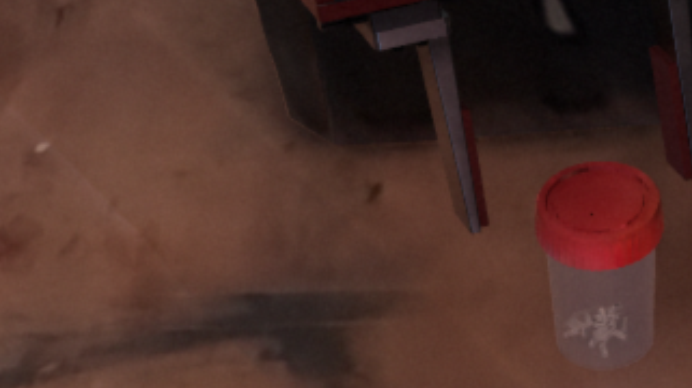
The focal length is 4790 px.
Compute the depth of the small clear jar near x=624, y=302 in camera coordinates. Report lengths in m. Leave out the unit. 1.63
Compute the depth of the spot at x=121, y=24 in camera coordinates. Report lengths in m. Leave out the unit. 1.83
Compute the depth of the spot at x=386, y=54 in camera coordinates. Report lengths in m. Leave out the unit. 1.72
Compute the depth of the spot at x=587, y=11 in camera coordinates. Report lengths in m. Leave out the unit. 1.71
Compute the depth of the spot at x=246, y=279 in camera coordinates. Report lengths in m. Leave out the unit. 1.71
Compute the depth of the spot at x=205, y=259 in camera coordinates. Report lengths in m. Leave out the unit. 1.72
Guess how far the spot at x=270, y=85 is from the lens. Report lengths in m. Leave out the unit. 1.79
